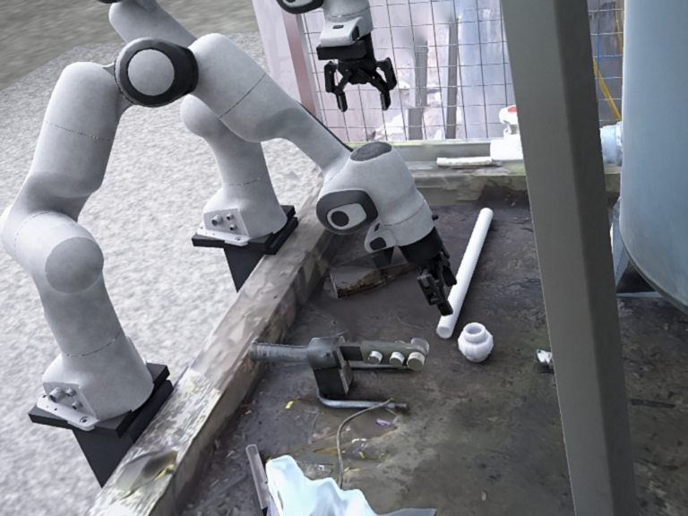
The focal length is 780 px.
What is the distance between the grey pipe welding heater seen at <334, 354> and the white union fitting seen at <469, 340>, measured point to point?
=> Close to 0.26 meters.
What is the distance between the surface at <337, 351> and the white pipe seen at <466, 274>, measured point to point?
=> Close to 0.42 meters.
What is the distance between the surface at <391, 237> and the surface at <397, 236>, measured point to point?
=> Close to 0.01 meters.
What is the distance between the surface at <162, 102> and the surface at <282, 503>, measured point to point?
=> Close to 0.63 meters.
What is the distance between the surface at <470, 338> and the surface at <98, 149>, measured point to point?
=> Close to 0.75 meters.
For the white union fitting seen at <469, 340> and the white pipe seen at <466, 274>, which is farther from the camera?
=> The white pipe is farther.
